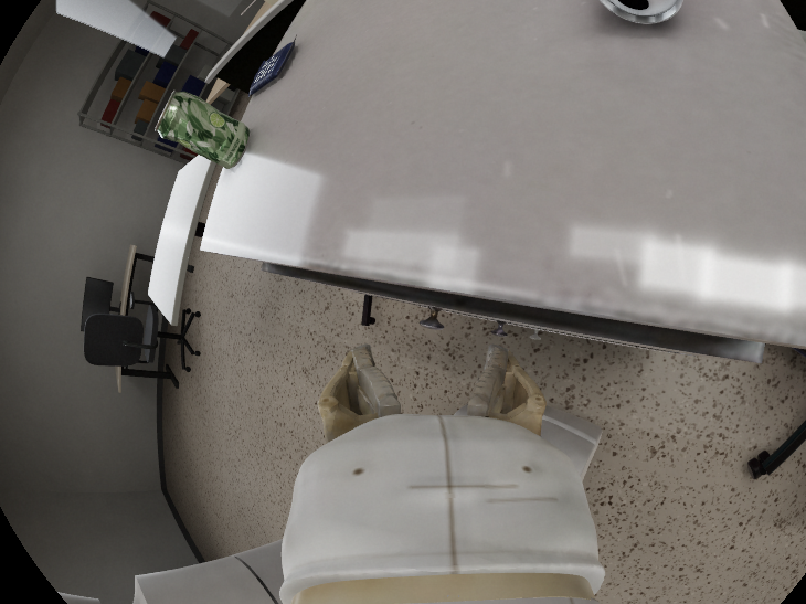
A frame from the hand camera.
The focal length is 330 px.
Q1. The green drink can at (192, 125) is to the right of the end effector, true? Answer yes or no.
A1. no

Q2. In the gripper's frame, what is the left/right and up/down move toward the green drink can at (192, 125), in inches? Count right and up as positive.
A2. (-10.4, 8.1)

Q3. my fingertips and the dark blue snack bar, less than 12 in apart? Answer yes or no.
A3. no

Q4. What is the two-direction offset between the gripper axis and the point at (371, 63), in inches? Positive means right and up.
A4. (-1.9, 8.8)

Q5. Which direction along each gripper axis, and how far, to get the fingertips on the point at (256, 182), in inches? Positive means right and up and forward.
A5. (-7.0, 5.1, 4.8)

